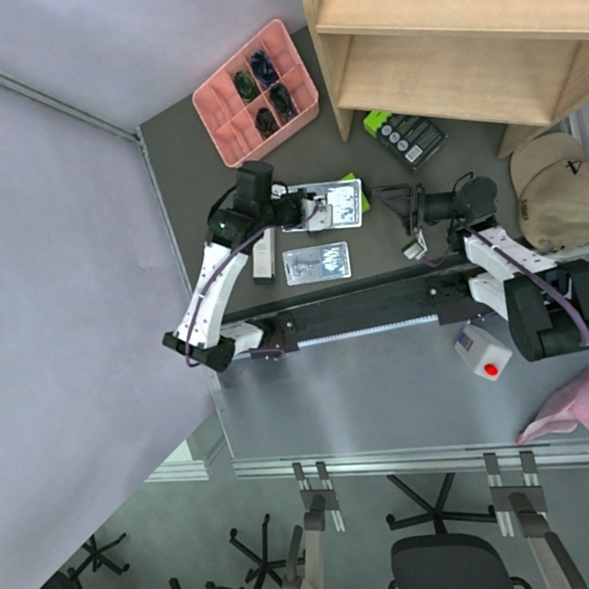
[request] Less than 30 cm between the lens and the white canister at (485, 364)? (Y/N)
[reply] N
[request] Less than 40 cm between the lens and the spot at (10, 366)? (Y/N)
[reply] N
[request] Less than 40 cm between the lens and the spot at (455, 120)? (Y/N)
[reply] N
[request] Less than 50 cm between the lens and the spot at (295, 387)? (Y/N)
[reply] N
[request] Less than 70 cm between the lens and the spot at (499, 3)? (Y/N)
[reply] Y
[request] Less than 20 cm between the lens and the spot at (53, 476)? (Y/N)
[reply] N
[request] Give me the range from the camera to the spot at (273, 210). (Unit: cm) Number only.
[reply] 54
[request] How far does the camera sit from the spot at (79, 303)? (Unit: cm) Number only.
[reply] 69
